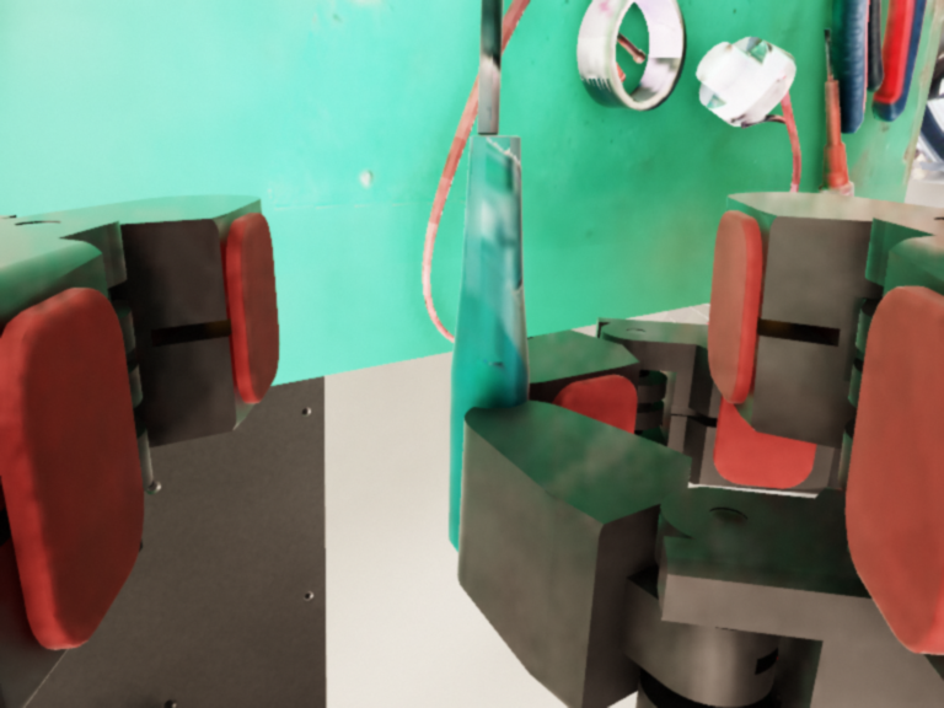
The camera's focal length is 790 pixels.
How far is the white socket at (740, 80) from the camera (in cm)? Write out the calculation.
Real span ≈ 4.2 cm
Endpoints: (697, 72), (787, 90)
Span in the image = √((787 − 697)² + (90 − 72)²) = 92 px
Depth = focal length × real span ÷ span in the image = 790 × 4.2 ÷ 92 = 36.1 cm
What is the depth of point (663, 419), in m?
0.247
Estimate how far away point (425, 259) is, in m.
0.287
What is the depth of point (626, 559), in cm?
13.2
